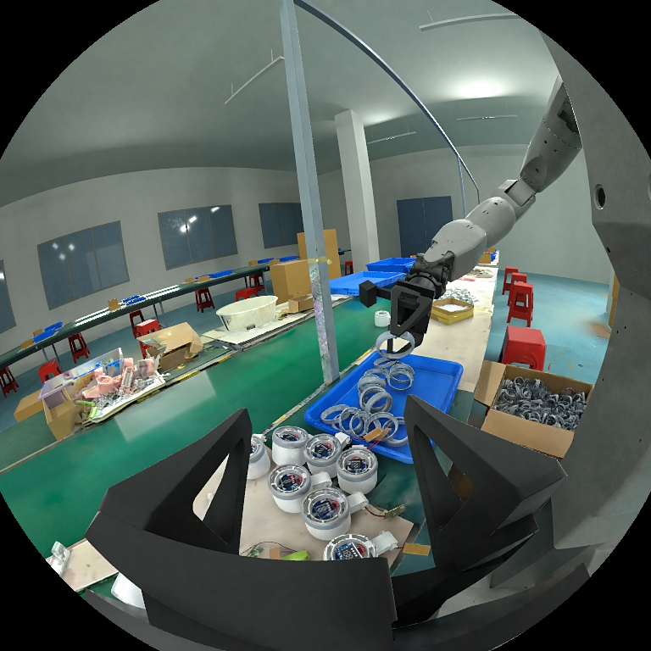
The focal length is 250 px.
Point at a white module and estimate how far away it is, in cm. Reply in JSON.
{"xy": [351, 545], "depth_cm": 19.5}
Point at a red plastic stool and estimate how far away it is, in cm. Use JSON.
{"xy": [531, 352], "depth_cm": 103.5}
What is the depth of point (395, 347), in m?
0.752
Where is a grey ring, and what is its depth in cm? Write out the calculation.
Pixel: (387, 334)
Opposite edges: (375, 344), (414, 346)
Apparent span = √((414 − 375)² + (346 − 344)²) = 39 px
True span ≈ 5.9 cm
Distance = focal length × true span / apparent span = 250 × 5.9 / 39 = 37.8 cm
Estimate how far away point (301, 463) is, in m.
0.362
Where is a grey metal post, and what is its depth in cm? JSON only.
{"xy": [322, 296], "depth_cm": 53.0}
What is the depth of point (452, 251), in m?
0.440
